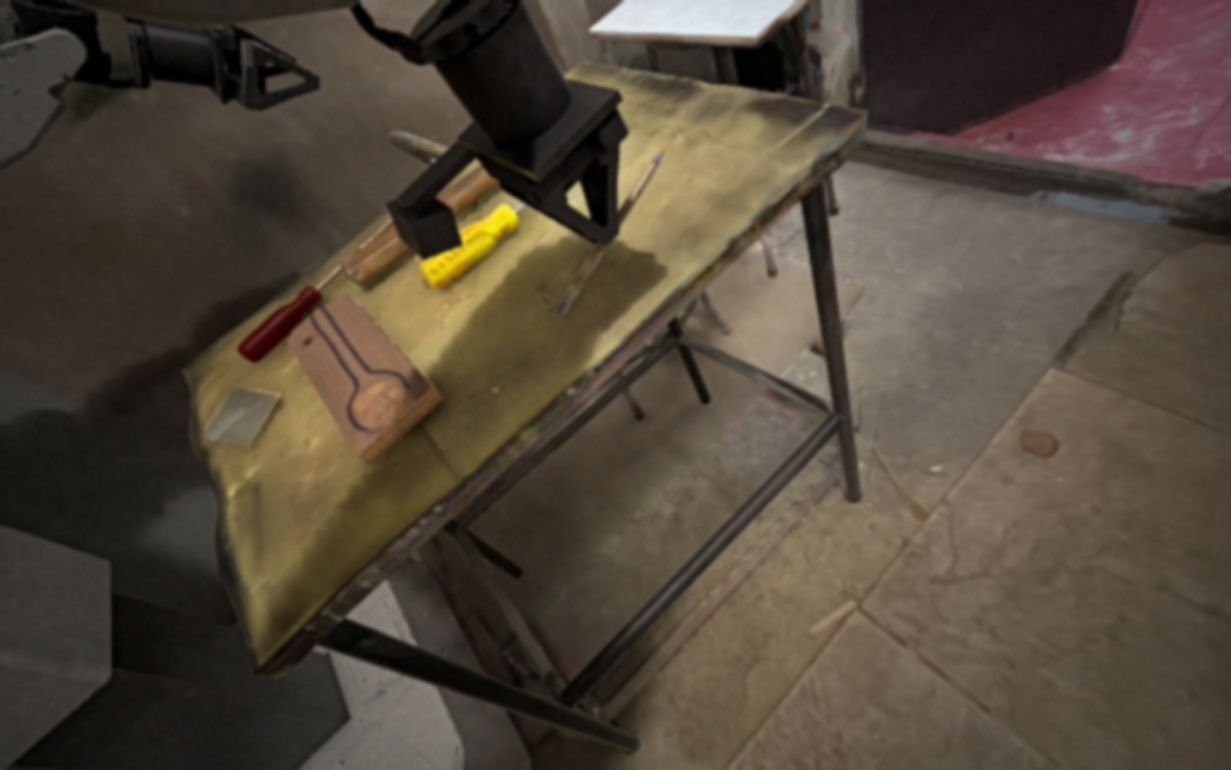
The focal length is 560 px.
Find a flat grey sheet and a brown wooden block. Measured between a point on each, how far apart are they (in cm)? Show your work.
Flat grey sheet: at (233, 414), depth ≈ 50.5 cm
Brown wooden block: at (349, 368), depth ≈ 47.2 cm
Difference across the image ≈ 12.7 cm
Depth difference = 50.5 - 47.2 = 3.3 cm
Distance = √(difference across the image² + depth difference²) = √(12.7² + 3.3²) = 13.1 cm
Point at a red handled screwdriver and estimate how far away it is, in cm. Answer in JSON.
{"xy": [295, 308], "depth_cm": 56.6}
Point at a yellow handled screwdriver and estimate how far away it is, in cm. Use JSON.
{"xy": [502, 216], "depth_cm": 51.8}
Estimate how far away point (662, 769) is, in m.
0.839
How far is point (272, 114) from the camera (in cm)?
92.5
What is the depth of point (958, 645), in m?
0.803
